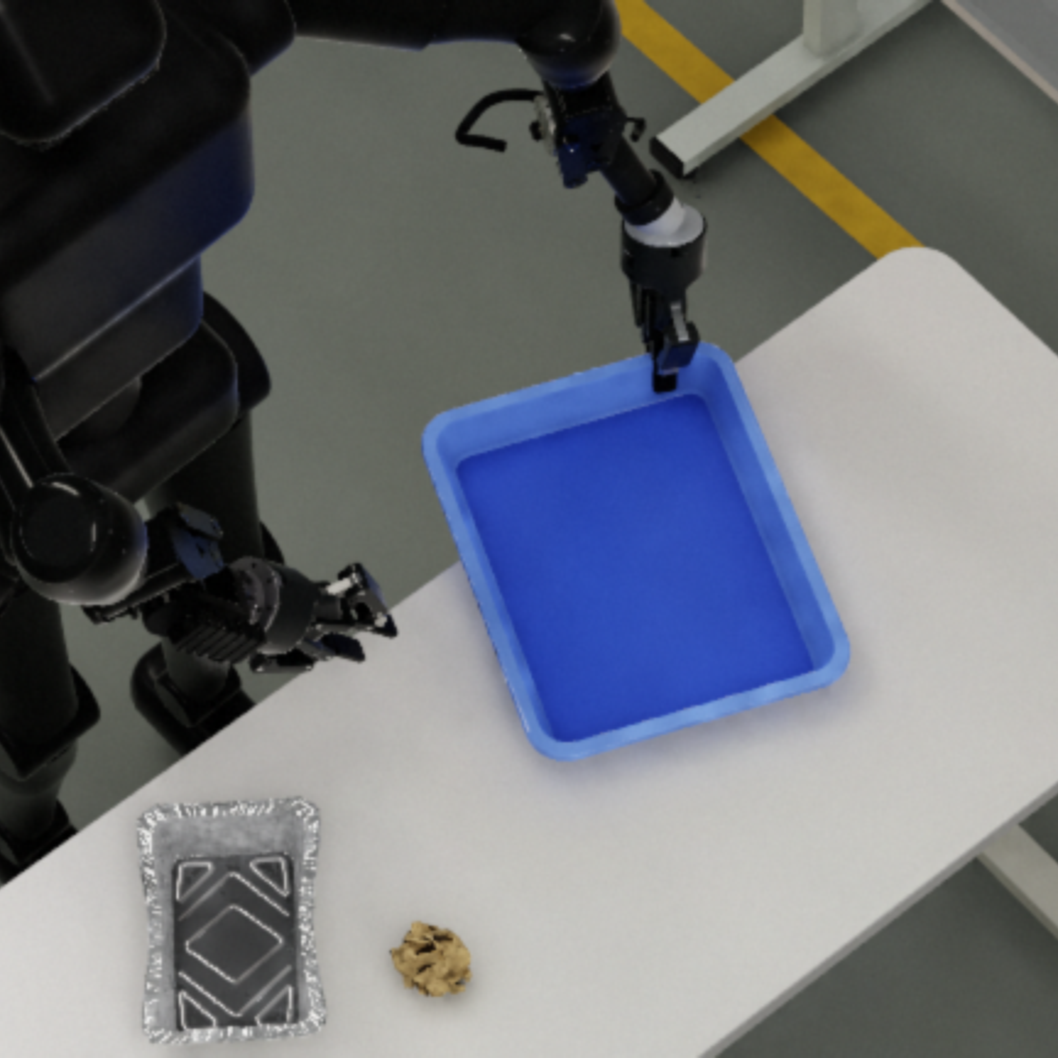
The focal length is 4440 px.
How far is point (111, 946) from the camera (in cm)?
377.9
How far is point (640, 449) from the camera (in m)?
3.984
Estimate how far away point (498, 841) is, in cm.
380.1
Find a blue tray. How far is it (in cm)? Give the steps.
Location: (694, 608)
Edges: (477, 607), (788, 492)
Size in pixels = √((788 - 477)² + (607 - 492)²) = 332 px
Real size ≈ 29.4 cm
Depth = focal length × real size / size in pixels = 4440 × 29.4 / 332 = 393.2 cm
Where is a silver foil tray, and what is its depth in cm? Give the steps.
Location: (221, 912)
Edges: (147, 924), (313, 918)
Size in pixels = √((313 - 147)² + (924 - 918)²) = 166 px
Real size ≈ 14.0 cm
Depth = focal length × real size / size in pixels = 4440 × 14.0 / 166 = 374.5 cm
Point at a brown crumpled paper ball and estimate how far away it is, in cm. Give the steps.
Location: (424, 949)
Edges: (393, 947), (472, 974)
Size in pixels = √((472 - 393)² + (974 - 947)²) = 83 px
Real size ≈ 6.9 cm
Depth = focal length × real size / size in pixels = 4440 × 6.9 / 83 = 369.1 cm
